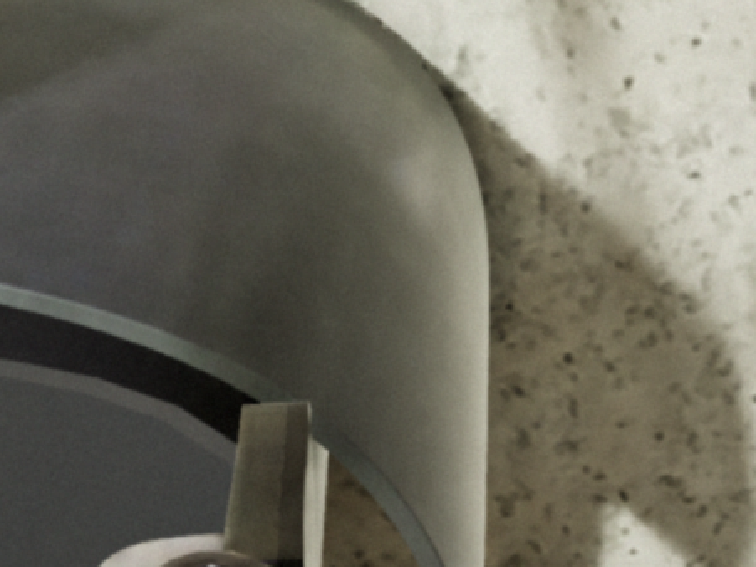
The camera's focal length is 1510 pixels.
Gripper fingertips — closer to the surface at [196, 272] or the surface at [491, 222]?
[A] the surface at [491, 222]
[B] the surface at [196, 272]
[B] the surface at [196, 272]
